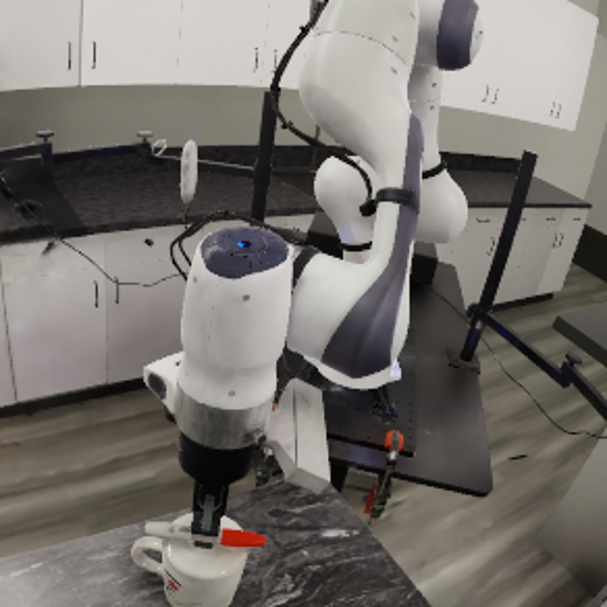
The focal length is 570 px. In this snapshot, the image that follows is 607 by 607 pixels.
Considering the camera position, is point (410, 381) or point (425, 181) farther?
point (410, 381)

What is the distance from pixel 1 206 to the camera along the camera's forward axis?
200.5 cm

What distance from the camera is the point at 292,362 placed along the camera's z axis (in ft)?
3.734

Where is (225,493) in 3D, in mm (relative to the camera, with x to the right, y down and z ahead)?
(-75, 189, 540)

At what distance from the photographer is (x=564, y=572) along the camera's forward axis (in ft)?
6.414

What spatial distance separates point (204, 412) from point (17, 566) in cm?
40.0

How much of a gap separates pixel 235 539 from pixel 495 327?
2.603 ft

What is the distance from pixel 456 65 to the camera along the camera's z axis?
0.633 m

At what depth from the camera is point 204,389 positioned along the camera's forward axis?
17.93 inches

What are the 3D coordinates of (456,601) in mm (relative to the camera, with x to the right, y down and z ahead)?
(577, 1021, 1775)

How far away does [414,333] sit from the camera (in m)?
1.332

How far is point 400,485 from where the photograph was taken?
226.0 centimetres

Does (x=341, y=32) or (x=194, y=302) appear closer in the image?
(x=194, y=302)

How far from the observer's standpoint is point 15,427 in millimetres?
2113

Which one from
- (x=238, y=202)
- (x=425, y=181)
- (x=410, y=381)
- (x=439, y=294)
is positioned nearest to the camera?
(x=425, y=181)

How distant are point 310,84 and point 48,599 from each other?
66.0cm

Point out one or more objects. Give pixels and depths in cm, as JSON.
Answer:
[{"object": "white mug", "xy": [204, 589], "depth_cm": 57.0}]
